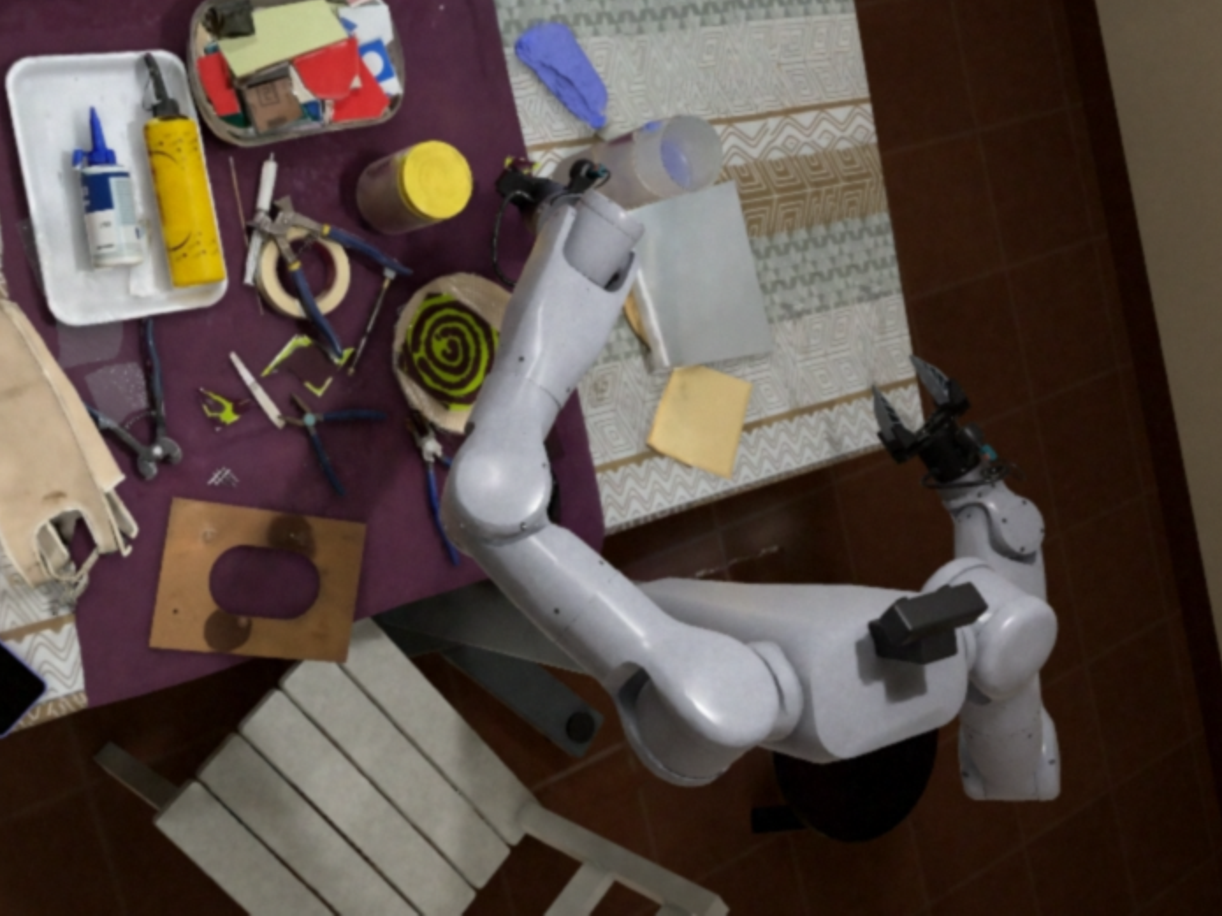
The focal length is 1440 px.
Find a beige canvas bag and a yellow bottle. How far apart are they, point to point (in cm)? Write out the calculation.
Beige canvas bag: pixel (13, 463), depth ≈ 145.1 cm
Yellow bottle: pixel (185, 169), depth ≈ 156.1 cm
Offset in the image plane ≈ 34.8 cm
Depth offset = 156.1 - 145.1 = 11.0 cm
Total distance = sqrt(offset in the image plane^2 + depth offset^2) = sqrt(34.8^2 + 11.0^2) = 36.5 cm
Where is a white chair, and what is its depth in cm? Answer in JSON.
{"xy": [447, 742], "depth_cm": 212.0}
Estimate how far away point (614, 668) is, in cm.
134.7
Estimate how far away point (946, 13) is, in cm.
331.8
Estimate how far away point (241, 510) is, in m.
1.648
